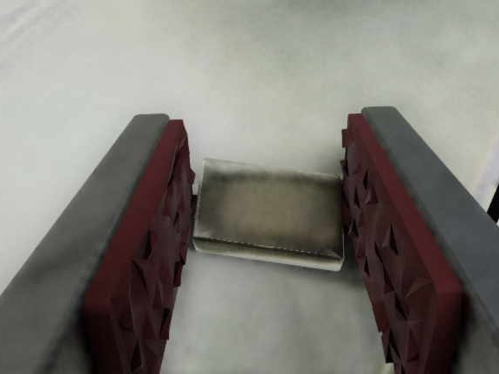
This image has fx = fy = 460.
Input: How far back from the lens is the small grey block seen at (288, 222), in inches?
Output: ~2.8in.
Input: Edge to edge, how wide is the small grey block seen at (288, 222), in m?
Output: ~0.015m.
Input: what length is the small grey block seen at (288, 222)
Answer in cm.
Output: ~2.3cm.
